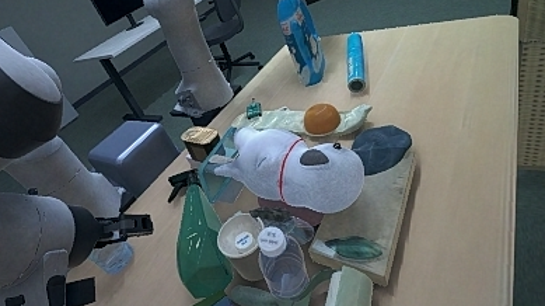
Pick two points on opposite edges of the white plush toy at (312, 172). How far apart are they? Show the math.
Real size ≈ 20.2 cm
Endpoints: (238, 155), (362, 185)
Size in pixels = √((362 − 238)² + (185 − 155)²) = 128 px
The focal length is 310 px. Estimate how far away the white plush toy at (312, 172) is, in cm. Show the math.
Distance = focal length × real size ÷ size in pixels = 310 × 20.2 ÷ 128 = 48.9 cm
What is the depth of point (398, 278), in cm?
41.2
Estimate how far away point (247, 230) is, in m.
0.497
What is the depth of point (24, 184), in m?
0.618
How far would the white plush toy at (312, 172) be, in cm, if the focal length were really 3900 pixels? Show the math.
Distance = focal length × real size ÷ size in pixels = 3900 × 20.2 ÷ 128 = 615.5 cm
